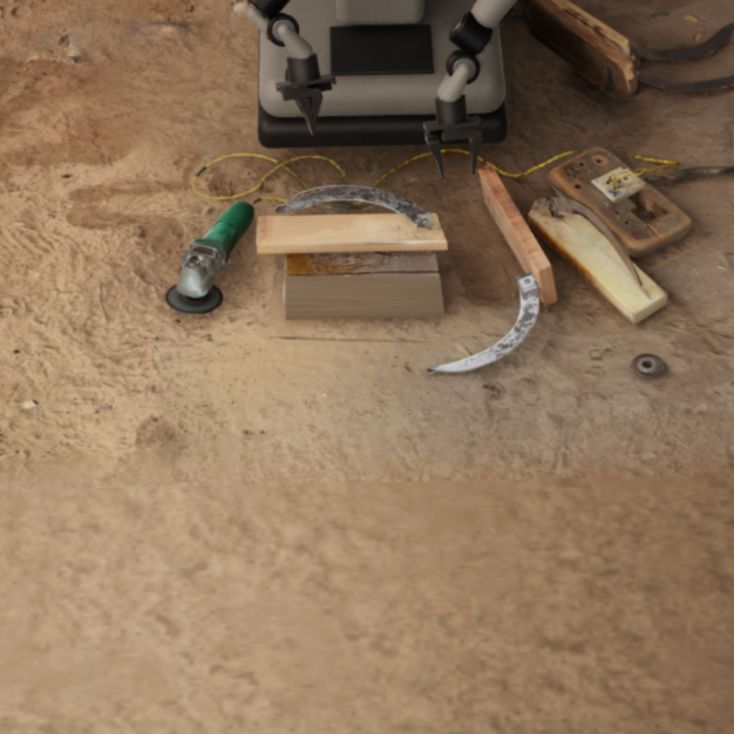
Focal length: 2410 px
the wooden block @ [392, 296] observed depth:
4.41 m
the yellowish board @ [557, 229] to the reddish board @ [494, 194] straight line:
0.14 m
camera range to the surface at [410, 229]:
4.43 m
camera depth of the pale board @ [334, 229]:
4.44 m
